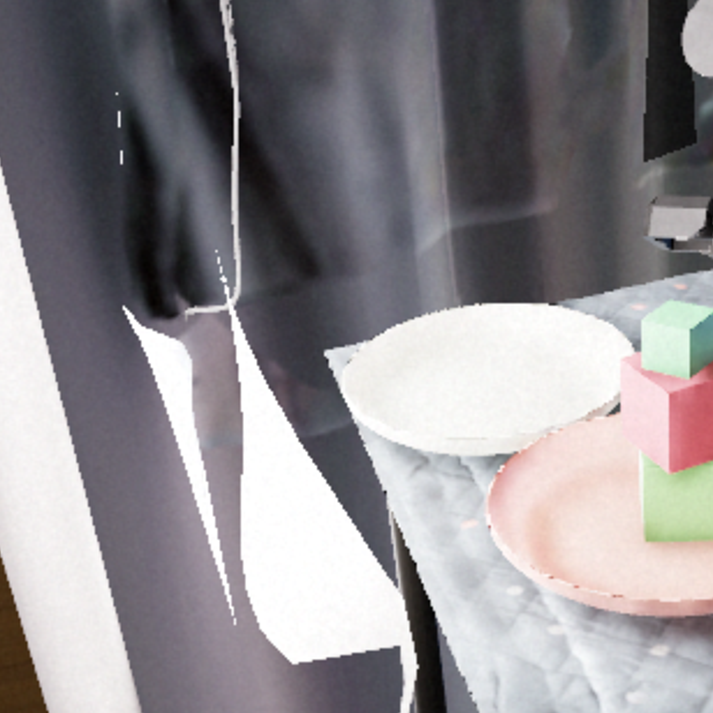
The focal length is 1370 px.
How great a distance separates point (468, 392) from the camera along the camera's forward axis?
0.96m

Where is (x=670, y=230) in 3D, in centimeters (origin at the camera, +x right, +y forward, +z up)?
(19.4, 86.8, 7.7)

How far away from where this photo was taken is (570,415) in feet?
2.99

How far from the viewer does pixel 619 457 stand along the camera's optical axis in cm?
84.7

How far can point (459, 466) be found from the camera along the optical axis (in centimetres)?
88.0

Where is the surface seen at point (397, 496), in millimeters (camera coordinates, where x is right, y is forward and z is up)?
(25, 857, -88)

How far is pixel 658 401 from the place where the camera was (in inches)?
28.70

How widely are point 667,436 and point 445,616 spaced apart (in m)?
0.15

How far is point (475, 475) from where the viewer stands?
86.7 centimetres

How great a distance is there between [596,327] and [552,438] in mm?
160

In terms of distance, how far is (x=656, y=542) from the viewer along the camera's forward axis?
768 millimetres

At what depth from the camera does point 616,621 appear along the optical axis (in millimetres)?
719
